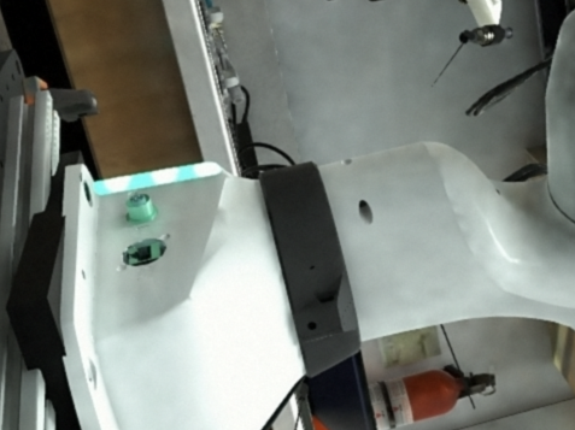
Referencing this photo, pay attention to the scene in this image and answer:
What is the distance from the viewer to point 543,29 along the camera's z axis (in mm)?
1666

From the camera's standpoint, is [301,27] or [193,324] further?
[301,27]

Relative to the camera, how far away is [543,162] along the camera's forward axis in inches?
69.11

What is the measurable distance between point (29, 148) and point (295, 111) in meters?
1.146

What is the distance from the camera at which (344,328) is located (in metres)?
0.571

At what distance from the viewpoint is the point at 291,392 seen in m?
0.767

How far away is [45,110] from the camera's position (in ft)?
2.093

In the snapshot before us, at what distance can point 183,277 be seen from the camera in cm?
52.7

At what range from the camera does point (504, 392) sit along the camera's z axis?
2016mm

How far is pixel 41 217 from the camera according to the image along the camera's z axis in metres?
0.556

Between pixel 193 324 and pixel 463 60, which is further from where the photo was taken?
pixel 463 60

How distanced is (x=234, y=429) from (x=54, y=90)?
0.302m

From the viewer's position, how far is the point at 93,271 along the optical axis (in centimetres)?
54.5

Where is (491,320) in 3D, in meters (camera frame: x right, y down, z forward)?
(0.382, 0.198, 1.951)

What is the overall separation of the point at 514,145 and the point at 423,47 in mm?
249

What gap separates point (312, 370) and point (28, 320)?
0.185 m

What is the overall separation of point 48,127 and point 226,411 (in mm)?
216

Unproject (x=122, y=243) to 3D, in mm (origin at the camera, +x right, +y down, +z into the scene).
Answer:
(-89, 15, 564)

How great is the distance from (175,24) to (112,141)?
14.7cm

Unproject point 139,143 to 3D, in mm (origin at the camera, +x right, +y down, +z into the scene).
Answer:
(-157, -75, 1101)
